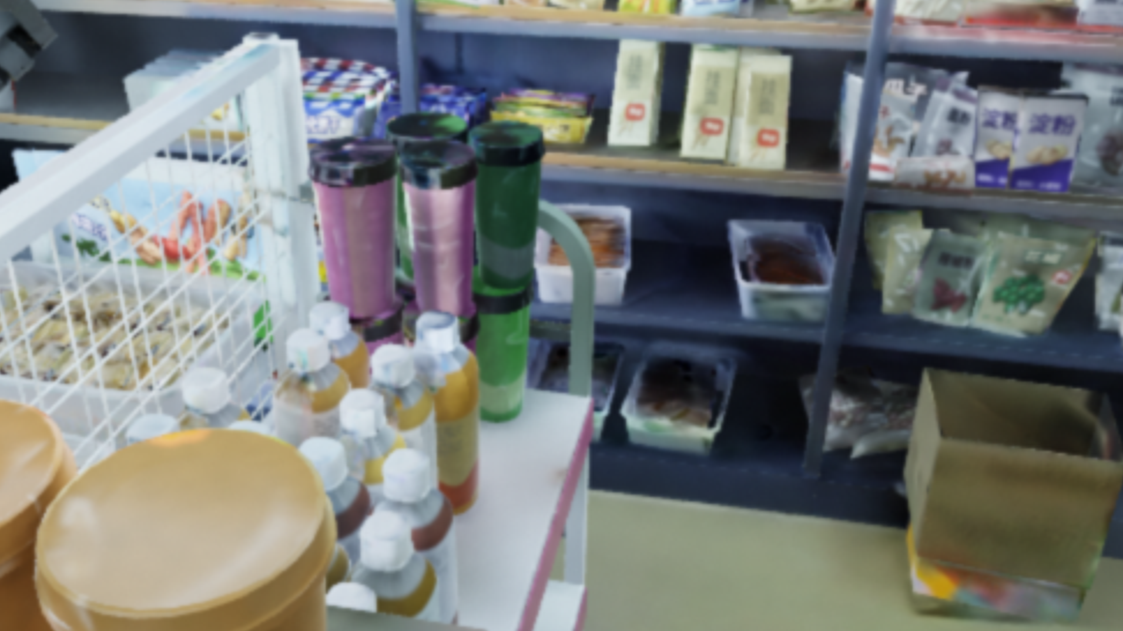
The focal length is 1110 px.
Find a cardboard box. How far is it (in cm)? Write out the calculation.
Pixel: (1052, 474)
Endpoints: (908, 455), (1118, 495)
Span in pixels = √((1118 - 908)² + (495 - 455)²) = 214 px
Actual span ≈ 41.3 cm
Distance from the camera = focal length × actual span / span in pixels = 1110 × 41.3 / 214 = 214.2 cm
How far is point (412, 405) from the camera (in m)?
0.856
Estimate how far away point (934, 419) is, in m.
2.173
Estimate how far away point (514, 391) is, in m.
1.079
